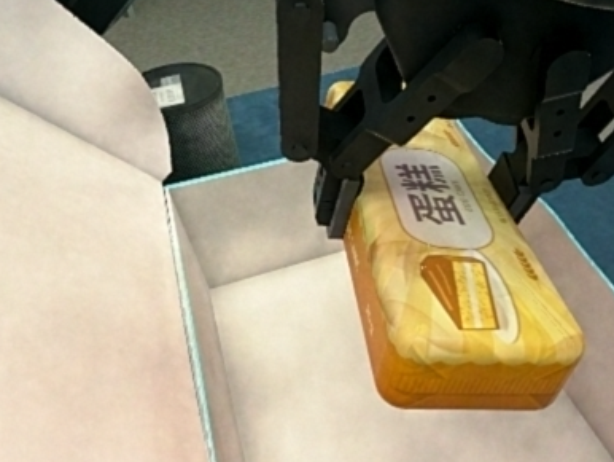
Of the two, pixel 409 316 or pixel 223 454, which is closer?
pixel 409 316

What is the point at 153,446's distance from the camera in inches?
8.10

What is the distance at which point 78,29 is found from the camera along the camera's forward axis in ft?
1.02

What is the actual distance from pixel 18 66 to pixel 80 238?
10.8 cm

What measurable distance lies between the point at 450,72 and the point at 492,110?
0.098 ft

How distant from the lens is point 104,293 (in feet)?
0.83

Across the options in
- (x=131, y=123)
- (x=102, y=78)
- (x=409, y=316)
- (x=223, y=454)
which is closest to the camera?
(x=409, y=316)

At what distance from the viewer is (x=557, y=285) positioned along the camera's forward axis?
1.032 feet

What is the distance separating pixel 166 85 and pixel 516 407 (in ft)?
1.30

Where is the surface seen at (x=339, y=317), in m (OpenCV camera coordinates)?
(0.024, 0.062, 0.397)

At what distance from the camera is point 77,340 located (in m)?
0.22

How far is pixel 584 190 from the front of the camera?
0.48 m

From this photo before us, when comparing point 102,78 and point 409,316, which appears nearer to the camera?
point 409,316

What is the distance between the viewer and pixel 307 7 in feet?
0.48

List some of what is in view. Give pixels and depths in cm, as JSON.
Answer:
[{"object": "yellow snack package", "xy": [489, 327], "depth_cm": 15.8}]

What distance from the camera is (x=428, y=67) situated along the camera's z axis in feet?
0.53

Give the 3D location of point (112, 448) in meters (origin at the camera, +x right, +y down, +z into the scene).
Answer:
(-0.067, 0.075, 0.192)

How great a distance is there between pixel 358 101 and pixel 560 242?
0.557ft
